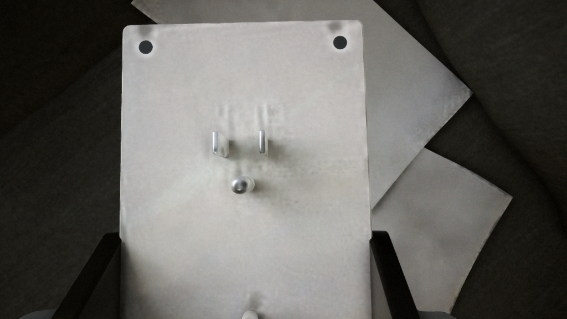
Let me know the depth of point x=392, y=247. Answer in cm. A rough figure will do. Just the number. 10
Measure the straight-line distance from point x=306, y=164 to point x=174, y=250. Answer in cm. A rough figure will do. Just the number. 5
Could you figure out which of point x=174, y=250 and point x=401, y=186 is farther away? point x=401, y=186
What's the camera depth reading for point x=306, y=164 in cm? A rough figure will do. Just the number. 10
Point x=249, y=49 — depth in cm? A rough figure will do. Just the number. 10
